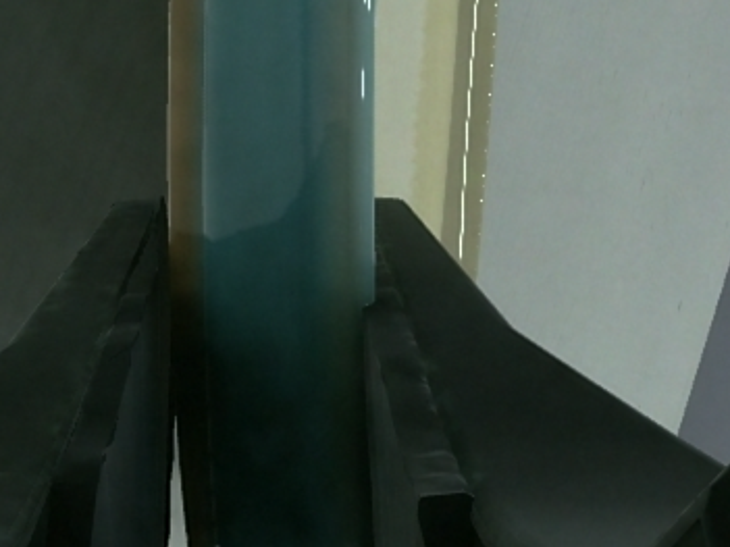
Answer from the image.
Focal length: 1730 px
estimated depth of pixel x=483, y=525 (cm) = 7.8
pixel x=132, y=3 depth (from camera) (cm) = 23.1
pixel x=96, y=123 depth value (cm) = 23.0
